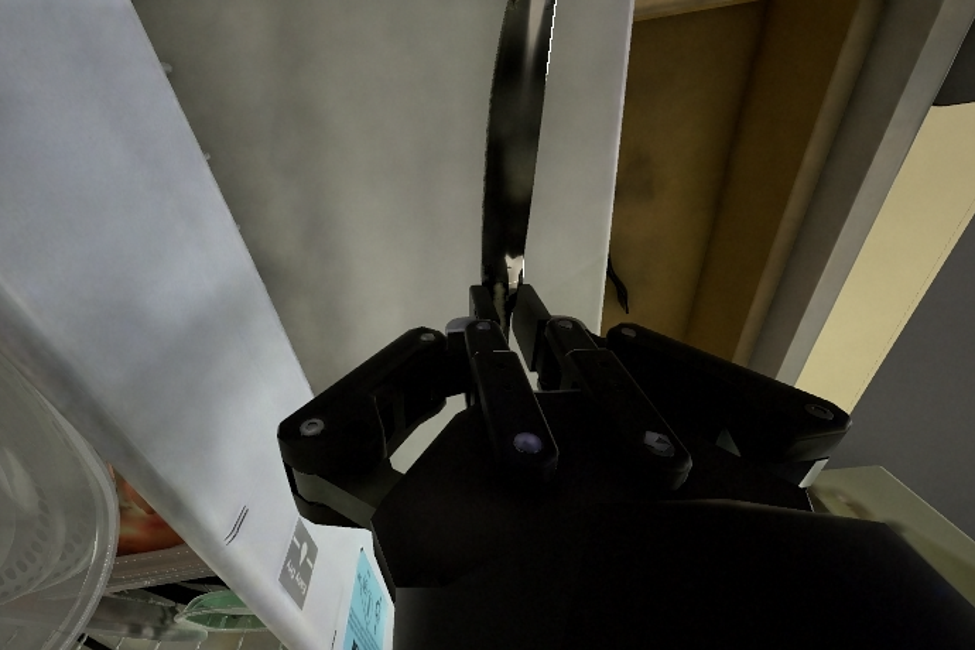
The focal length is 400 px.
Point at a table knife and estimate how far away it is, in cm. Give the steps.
Pixel: (510, 123)
Edges: (484, 166), (535, 172)
Size in the image = sqrt((535 - 484)**2 + (172 - 166)**2) = 51 px
Real size ~ 1.8 cm
Distance from the camera = focal length * real size / size in the image = 400 * 1.8 / 51 = 14.1 cm
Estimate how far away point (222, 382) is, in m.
0.154
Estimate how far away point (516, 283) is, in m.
0.163
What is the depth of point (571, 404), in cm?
9.8
